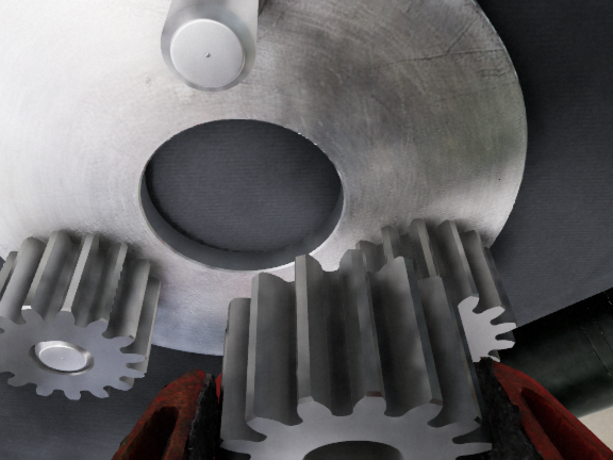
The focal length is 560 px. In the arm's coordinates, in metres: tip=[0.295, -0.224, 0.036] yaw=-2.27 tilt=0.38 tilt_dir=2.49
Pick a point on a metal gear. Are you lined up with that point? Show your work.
Metal gear: at (46, 285)
Where the gripper would land: (321, 174)
Error right in the picture ≈ -0.066 m
Error up in the picture ≈ -0.011 m
Picture right, in the arm's axes = (cos(yaw), sin(yaw)) = (cos(-2.27), sin(-2.27)) = (-0.644, -0.765)
Picture up, in the arm's axes = (-sin(yaw), cos(yaw)) = (0.765, -0.644)
Move = error right × picture right + error up × picture up = -0.066 × (-0.644, -0.765) + (-0.011) × (0.765, -0.644) = (0.034, 0.058) m
New position = tip + move = (0.295, -0.224) + (0.034, 0.058) = (0.329, -0.166) m
Length of the move = √(0.034² + 0.058²) = 0.067 m
Lined up (within 0.02 m)? 0.067 ≥ 0.02, so no
